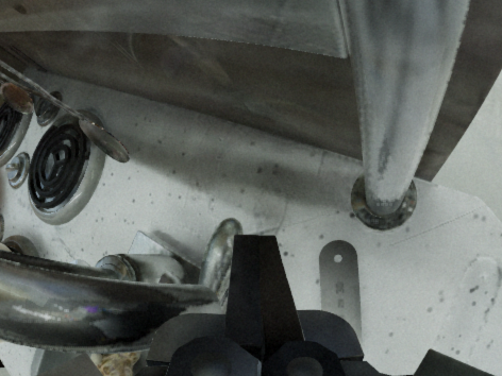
Looking through the camera, the ladle at pixel <98, 133> is about nineteen centimetres away.
Looking down the gripper's axis, the fingertips are behind the hob knob at pixel <12, 170> by twenty-six centimetres.
With respect to the gripper tips, the lateral displacement of the hob knob at pixel <12, 170> is thirty-one centimetres left.
The displacement from the fingertips to the spoon at pixel <19, 99> in the end-effector frame is twenty-five centimetres left, two centimetres up and twenty-two centimetres forward.
Depth-wise, along the approach, the spot at <312, 143> lies in front of the fingers by fifteen centimetres.
